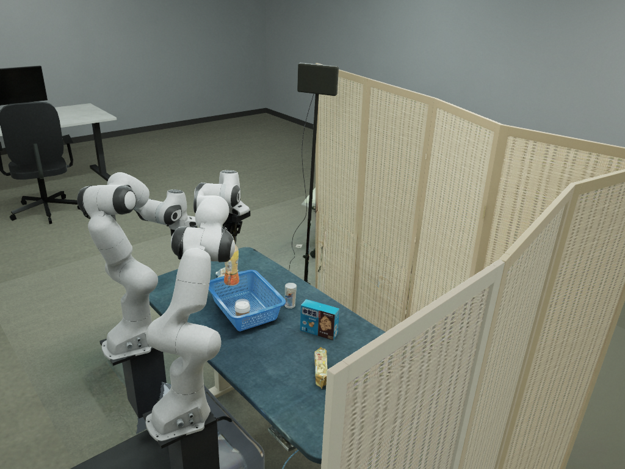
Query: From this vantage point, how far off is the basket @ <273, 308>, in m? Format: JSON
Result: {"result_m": 2.35}
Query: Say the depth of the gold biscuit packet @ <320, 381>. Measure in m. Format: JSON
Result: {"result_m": 2.05}
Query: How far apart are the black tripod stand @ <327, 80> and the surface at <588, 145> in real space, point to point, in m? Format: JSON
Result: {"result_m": 1.37}
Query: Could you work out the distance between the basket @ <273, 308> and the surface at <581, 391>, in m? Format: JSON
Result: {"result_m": 1.31}
